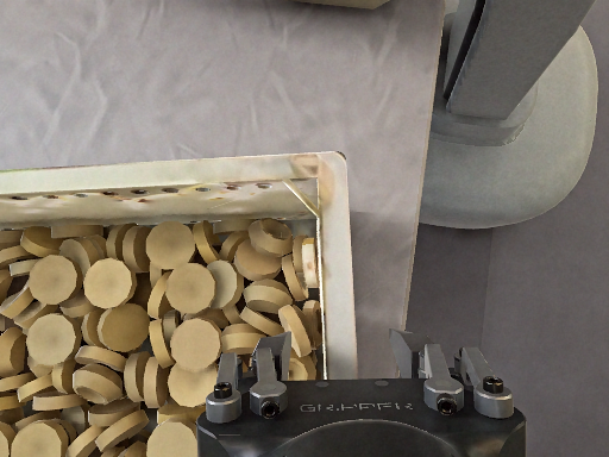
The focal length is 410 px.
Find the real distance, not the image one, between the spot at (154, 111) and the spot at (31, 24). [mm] 159 millimetres
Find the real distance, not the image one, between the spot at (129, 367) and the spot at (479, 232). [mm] 1000 millimetres
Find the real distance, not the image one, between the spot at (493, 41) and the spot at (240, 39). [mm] 375 millimetres
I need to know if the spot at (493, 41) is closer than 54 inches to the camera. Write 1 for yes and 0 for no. 1
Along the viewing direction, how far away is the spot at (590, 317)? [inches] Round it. 42 inches
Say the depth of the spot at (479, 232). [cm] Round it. 110 centimetres
